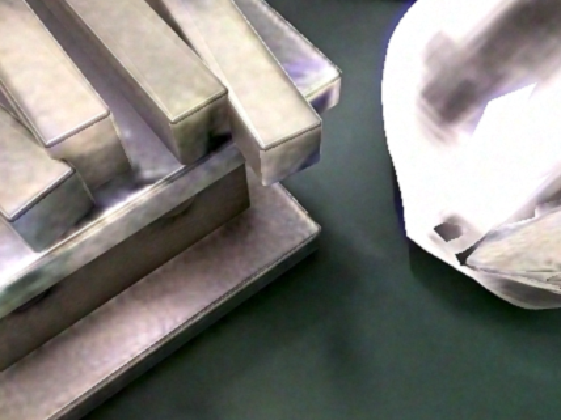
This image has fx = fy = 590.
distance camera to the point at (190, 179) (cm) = 15.1
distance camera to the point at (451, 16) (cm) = 18.4
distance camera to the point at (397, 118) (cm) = 21.0
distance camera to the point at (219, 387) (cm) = 22.6
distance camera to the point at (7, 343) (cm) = 20.2
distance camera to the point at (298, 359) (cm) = 23.1
